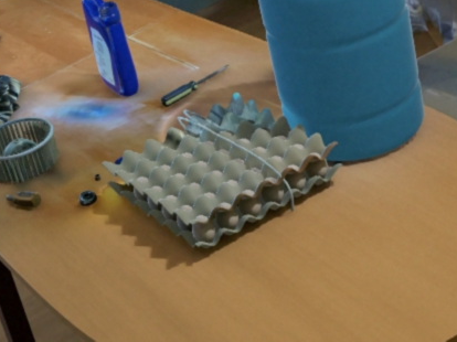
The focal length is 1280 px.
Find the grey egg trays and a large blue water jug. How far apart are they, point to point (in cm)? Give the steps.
Grey egg trays: at (177, 189), depth ≈ 220.4 cm
Large blue water jug: at (353, 23), depth ≈ 212.1 cm
Gap in the image plane ≈ 40.2 cm
Depth gap = 220.4 - 212.1 = 8.3 cm
Total distance = √(gap in the image plane² + depth gap²) = √(40.2² + 8.3²) = 41.0 cm
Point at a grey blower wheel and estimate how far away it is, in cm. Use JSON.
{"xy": [11, 153], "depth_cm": 252.2}
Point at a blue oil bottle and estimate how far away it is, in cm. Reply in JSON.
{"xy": [120, 56], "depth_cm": 264.3}
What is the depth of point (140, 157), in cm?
233.9
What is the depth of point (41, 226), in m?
2.336
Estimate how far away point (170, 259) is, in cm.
214.0
